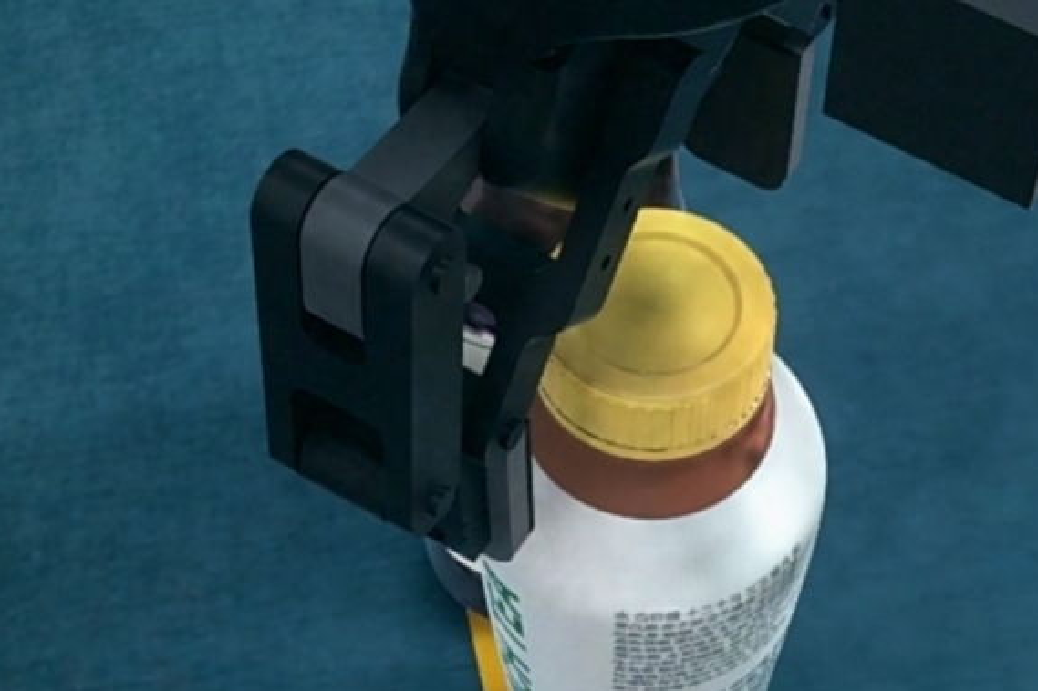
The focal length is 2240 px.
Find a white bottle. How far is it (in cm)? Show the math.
Location: (604, 646)
Endpoints: (485, 595), (778, 652)
Apparent size = sqrt((778 - 485)^2 + (652 - 595)^2) = 298 px
Physical size: about 5.9 cm
Depth = focal length * physical size / apparent size = 2240 * 5.9 / 298 = 44.3 cm
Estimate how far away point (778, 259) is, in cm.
65.1
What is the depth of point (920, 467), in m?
0.616
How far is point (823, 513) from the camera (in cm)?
60.7
